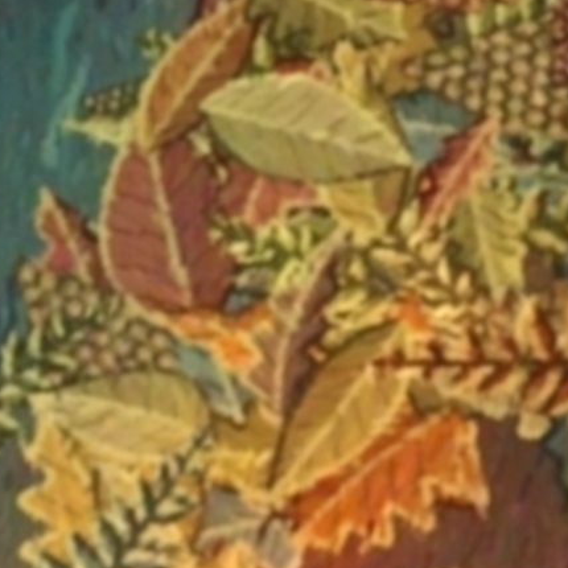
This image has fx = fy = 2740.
the spot at (188, 239) distance from lens	1121 mm
depth of the spot at (523, 408)	1088 mm
measured depth of the spot at (292, 426)	1091 mm
real distance the spot at (112, 496) to the spot at (188, 239)	112 mm
